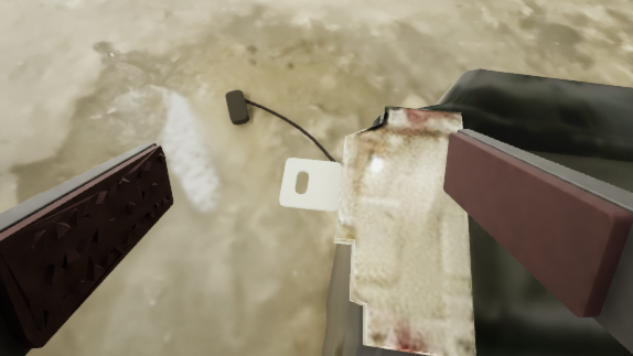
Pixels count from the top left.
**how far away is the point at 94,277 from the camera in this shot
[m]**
0.06 meters

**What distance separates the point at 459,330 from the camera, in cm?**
12 centimeters

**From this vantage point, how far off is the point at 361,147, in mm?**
151 millimeters

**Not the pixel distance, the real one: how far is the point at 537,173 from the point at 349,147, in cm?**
10 centimeters

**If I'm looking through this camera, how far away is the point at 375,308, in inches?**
5 inches

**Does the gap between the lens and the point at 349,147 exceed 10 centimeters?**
Yes

